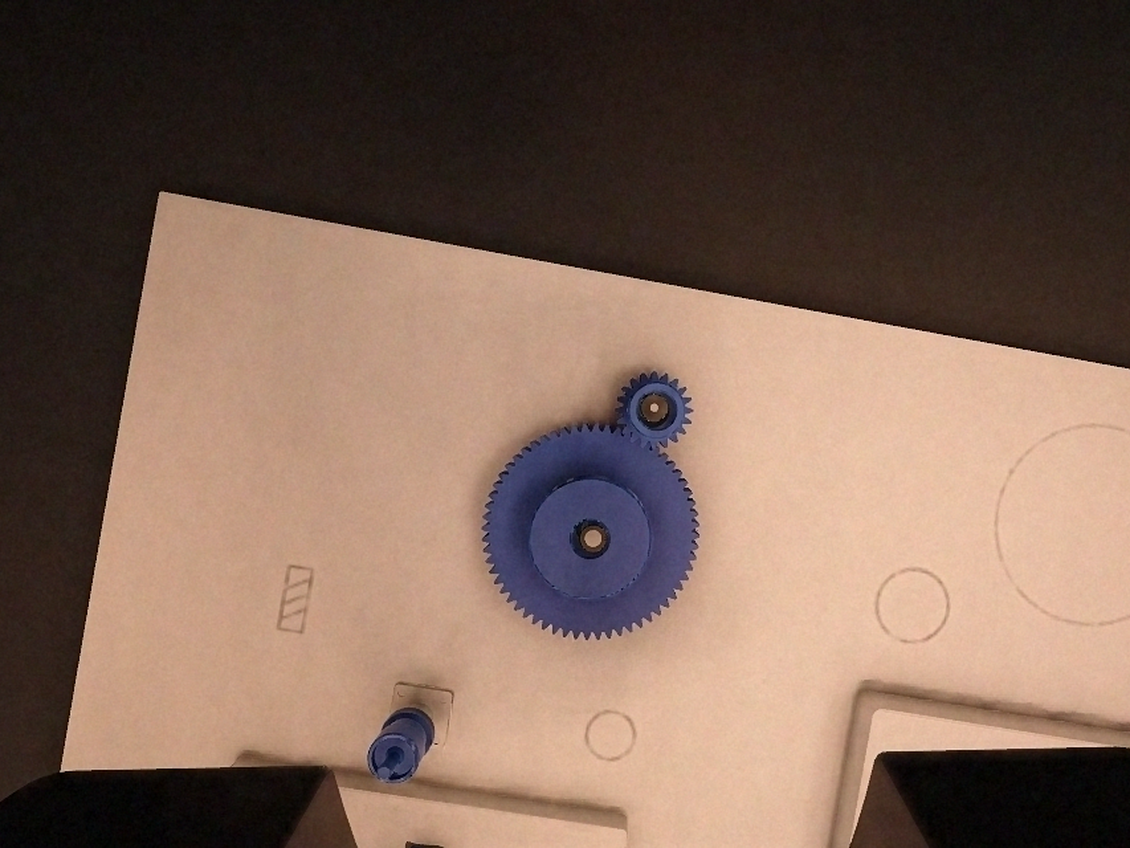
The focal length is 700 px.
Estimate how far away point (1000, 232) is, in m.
0.222
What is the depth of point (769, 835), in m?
0.215
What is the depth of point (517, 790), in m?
0.212
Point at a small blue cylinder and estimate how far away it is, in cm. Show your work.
Location: (411, 726)
Opposite edges: (379, 780), (422, 711)
Size in the image = sqrt((422 - 379)^2 + (780 - 711)^2) = 81 px
Physical size: about 2.2 cm
Depth = focal length * physical size / size in the image = 700 * 2.2 / 81 = 19.0 cm
